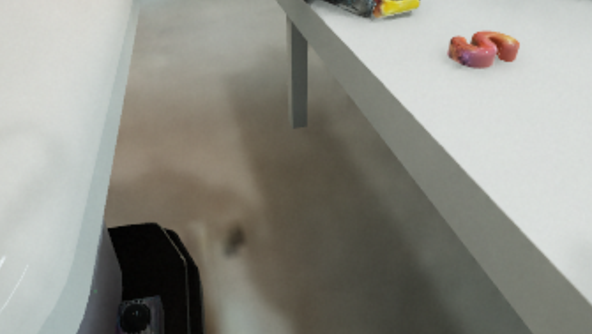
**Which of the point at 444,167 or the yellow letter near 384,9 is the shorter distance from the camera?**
point at 444,167

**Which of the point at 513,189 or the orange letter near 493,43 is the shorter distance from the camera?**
point at 513,189

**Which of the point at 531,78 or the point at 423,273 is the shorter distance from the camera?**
point at 531,78

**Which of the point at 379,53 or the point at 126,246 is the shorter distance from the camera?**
point at 379,53

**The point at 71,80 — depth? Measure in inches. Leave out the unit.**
7.0

